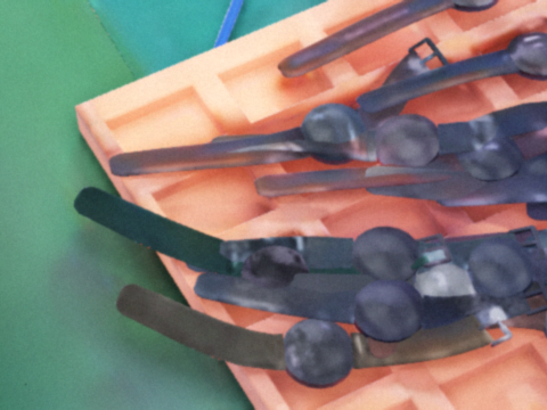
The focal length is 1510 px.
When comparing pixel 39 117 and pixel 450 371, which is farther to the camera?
pixel 39 117

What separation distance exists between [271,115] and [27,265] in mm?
190

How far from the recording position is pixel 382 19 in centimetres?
105.0

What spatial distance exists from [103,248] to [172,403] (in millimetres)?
124

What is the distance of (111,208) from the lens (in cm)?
95.9

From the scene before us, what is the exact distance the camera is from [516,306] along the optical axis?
916mm

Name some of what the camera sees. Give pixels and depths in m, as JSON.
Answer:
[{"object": "watch", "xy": [320, 360], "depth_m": 0.896}]

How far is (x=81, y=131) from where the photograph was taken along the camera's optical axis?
103.6cm

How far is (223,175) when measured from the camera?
998 mm

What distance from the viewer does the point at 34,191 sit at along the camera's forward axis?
1012 mm

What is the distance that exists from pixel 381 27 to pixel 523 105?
0.117 meters

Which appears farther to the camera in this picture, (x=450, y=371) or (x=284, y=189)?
(x=284, y=189)

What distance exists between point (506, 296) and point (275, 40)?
25.7cm

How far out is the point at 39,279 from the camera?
0.972 m

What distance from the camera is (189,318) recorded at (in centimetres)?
90.8

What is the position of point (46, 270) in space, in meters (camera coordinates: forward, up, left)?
(0.976, -0.042, 0.147)

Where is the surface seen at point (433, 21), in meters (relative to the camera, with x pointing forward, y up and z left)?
(1.059, 0.129, -0.112)

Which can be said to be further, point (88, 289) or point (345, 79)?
point (345, 79)
